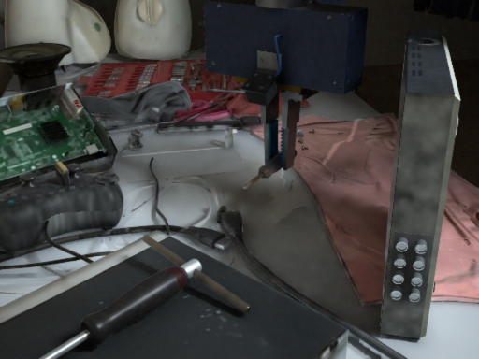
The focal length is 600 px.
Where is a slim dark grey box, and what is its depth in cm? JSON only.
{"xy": [436, 123], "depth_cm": 38.9}
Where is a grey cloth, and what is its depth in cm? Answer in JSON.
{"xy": [157, 99], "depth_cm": 91.0}
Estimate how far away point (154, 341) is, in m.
0.393
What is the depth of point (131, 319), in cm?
39.8
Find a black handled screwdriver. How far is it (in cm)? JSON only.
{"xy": [94, 334], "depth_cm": 37.8}
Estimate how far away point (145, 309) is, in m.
0.404
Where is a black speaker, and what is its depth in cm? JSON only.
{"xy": [33, 75], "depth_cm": 106.6}
